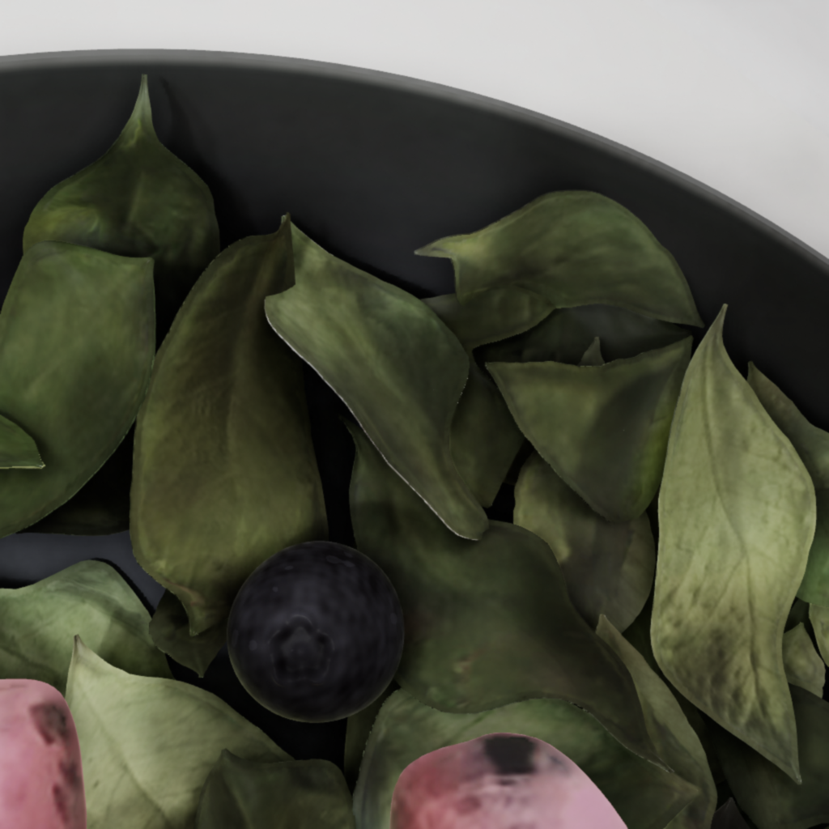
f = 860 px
what's the forward distance to the spot at pixel column 277, row 399 from the fingertips along the tool axis
about 32 millimetres
Report the horizontal and vertical correction that brings the gripper in line with the spot at pixel column 100, row 82.
17 millimetres to the left / 41 millimetres up
tcp to the loose leaf at column 734, row 522 along the approach axis, how far
about 33 millimetres
my fingertips and the spot at pixel column 268, row 83: how far apart?
about 56 millimetres
how far is the spot at pixel column 100, row 82 in front of gripper along the direction its pointing
about 34 millimetres
Give the lateral move that would center the gripper on the loose leaf at column 734, row 522.
52 millimetres to the right
